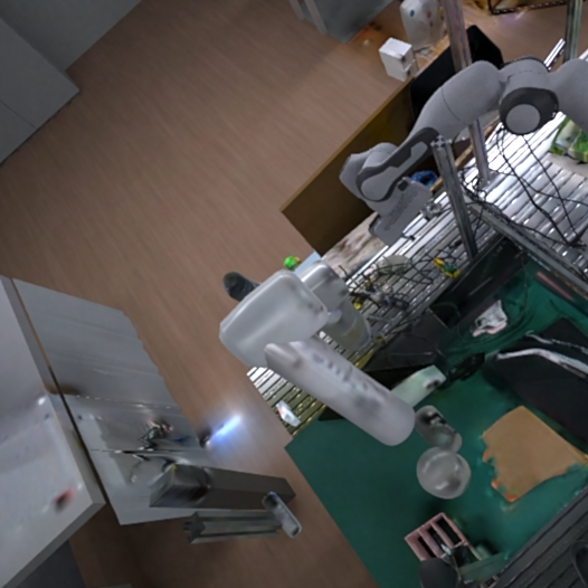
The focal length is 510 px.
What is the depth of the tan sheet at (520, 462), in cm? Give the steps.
Real size ≈ 22.2 cm
Edges: (495, 488), (553, 430)
Size in the image = sqrt((553 - 495)^2 + (488 - 430)^2) = 82 px
Distance from the camera = focal length * real size / size in the image = 510 * 22.2 / 82 = 138.1 cm
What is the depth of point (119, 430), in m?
2.144
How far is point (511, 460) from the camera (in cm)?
137.4
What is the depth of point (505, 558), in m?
1.301
